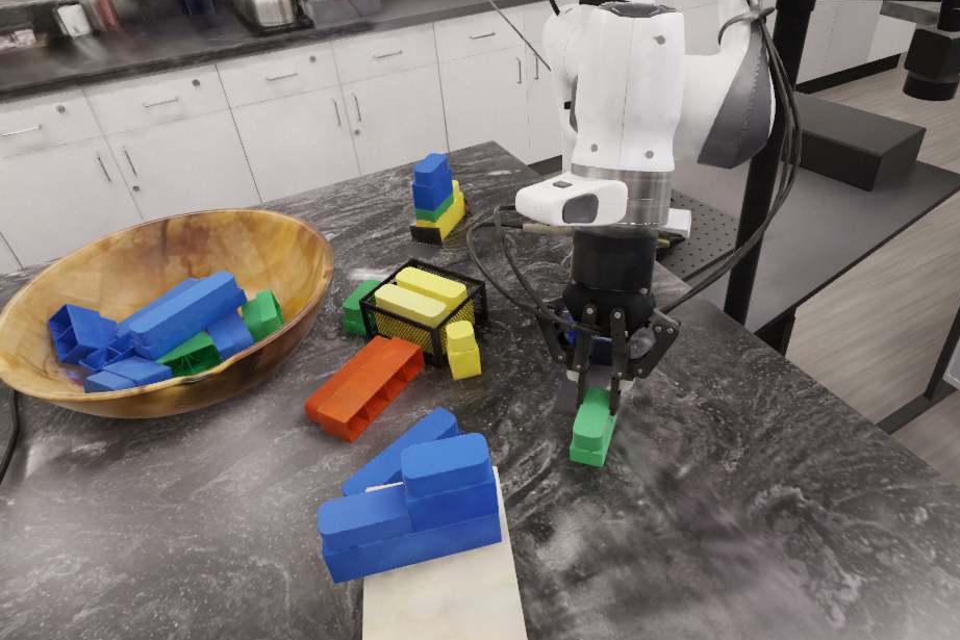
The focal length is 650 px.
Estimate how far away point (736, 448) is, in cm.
63.5
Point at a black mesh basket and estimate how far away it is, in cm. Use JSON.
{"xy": [437, 338], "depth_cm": 71.2}
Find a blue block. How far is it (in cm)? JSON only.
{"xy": [382, 519], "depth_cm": 45.1}
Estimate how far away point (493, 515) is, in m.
0.47
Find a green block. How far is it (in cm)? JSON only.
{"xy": [594, 431], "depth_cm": 58.8}
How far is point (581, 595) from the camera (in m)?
0.52
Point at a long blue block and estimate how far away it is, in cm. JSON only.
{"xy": [209, 305], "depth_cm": 75.2}
